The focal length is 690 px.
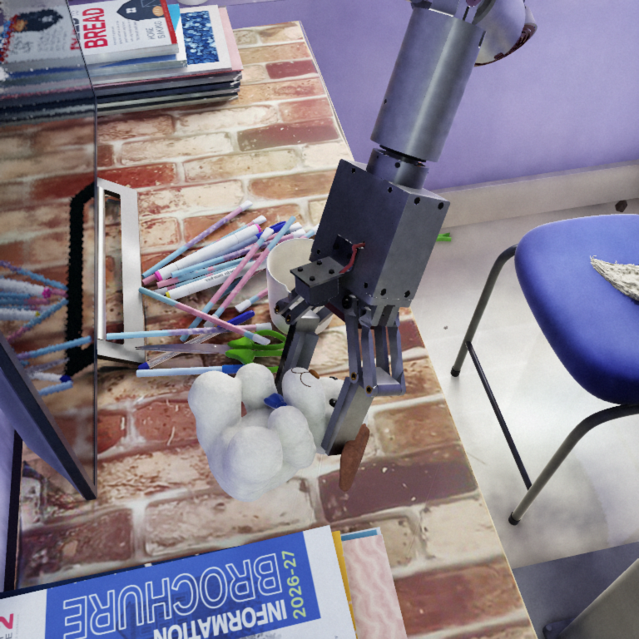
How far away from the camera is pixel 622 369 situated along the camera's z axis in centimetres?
112.7

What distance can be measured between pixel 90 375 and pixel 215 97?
1.864ft

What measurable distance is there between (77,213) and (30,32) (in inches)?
7.21

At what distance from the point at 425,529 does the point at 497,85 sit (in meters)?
1.34

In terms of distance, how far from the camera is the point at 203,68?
105.9 centimetres

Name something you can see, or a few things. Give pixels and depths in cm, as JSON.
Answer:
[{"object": "magazine", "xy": [207, 51], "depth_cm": 108.8}, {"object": "blue chair", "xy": [597, 357], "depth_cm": 113.9}, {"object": "green scissors", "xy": [238, 353], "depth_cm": 76.9}, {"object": "pencil", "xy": [203, 264], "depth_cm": 84.9}, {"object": "book", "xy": [179, 81], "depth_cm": 105.9}]

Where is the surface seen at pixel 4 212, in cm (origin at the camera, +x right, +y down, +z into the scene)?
(-22.6, -7.7, 49.9)

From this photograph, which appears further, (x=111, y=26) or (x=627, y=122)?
(x=627, y=122)

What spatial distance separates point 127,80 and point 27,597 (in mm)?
757

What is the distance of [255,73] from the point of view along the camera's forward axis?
1143 mm

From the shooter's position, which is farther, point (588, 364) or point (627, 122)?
point (627, 122)

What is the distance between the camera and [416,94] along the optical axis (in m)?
0.45

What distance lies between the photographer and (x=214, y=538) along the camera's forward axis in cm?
65.3

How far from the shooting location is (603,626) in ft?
3.58

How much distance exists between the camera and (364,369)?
48.4cm

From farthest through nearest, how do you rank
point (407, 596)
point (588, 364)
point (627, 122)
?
point (627, 122) > point (588, 364) > point (407, 596)

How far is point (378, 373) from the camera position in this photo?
0.50 meters

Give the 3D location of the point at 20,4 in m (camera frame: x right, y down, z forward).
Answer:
(-0.278, -0.293, 0.647)
